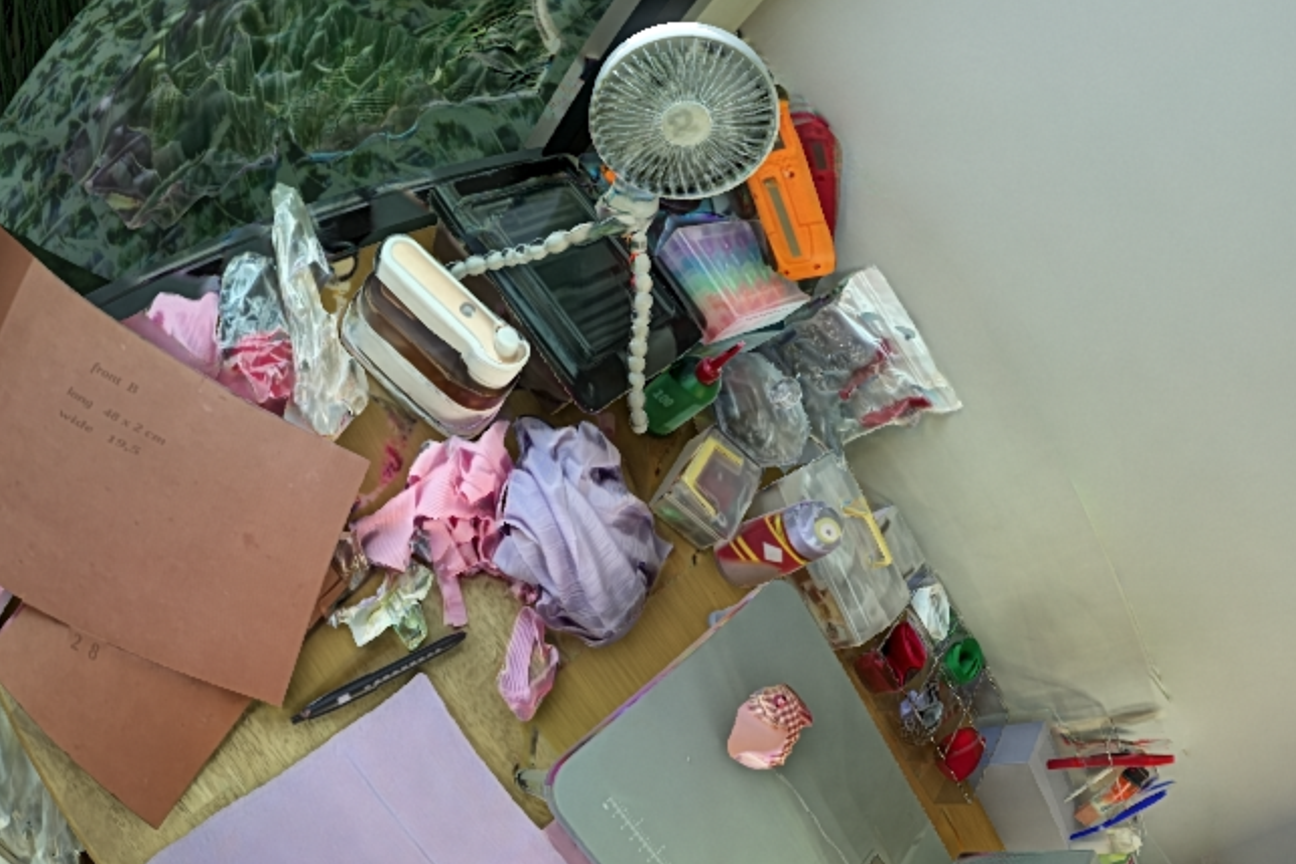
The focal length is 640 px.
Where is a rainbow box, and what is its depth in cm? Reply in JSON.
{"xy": [718, 252], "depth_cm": 51.8}
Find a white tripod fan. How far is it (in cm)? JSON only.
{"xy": [674, 117], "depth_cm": 34.5}
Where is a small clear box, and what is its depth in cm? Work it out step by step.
Pixel: (700, 494)
Edges: (681, 531), (736, 449)
Span in pixels = √((736 − 681)² + (531 − 449)²) = 99 px
Physical span ≈ 8.8 cm
Depth = focal length × physical span ÷ span in pixels = 640 × 8.8 ÷ 99 = 56.9 cm
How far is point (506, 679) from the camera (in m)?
0.439
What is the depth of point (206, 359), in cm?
33.0
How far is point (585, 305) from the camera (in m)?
0.464
